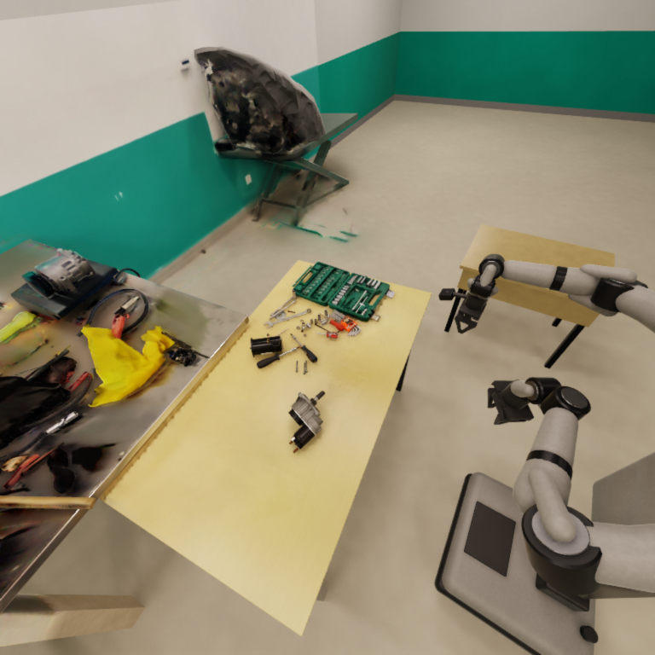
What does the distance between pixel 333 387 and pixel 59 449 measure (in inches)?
33.34

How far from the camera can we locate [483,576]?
44.75 inches

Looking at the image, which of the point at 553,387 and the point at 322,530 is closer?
the point at 553,387

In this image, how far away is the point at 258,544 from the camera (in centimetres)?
80.0

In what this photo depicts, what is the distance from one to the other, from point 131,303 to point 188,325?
28.4 cm

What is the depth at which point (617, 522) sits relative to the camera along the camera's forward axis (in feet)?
2.16

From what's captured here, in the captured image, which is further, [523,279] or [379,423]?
[379,423]

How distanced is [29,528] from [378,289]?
1334 mm

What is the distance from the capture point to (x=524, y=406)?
74.3cm

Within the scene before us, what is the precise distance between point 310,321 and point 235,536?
756 mm

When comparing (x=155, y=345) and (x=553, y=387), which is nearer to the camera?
(x=553, y=387)

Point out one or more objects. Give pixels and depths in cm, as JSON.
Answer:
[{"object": "yellow cloth", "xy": [114, 373], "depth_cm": 108.9}, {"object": "starter drive housing", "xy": [298, 437], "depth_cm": 93.1}, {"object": "grey cast housing", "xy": [313, 421], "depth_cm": 95.1}, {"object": "green socket case", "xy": [327, 281], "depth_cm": 144.7}]

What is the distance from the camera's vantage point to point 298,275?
1.52 metres

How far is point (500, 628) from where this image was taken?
3.641 feet

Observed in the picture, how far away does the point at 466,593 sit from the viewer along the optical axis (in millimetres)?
1112

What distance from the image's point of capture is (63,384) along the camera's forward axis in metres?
1.09

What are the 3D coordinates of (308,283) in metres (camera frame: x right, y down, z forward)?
(-0.089, -0.204, 1.447)

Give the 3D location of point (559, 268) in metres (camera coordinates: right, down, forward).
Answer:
(0.602, -0.154, 0.809)
